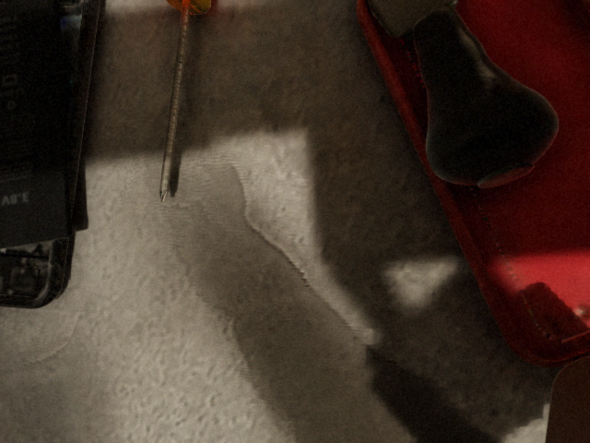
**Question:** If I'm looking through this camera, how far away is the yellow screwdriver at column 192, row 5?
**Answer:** Approx. 5.8 in.

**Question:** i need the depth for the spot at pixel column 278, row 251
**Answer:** Approx. 5.4 in.

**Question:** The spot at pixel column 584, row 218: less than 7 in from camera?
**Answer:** Yep.

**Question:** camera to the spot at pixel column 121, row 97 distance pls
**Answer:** Approx. 6.0 in.

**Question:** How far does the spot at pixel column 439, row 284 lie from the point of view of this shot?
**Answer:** Approx. 5.2 in.

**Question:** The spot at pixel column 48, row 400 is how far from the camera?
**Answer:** Approx. 5.5 in.

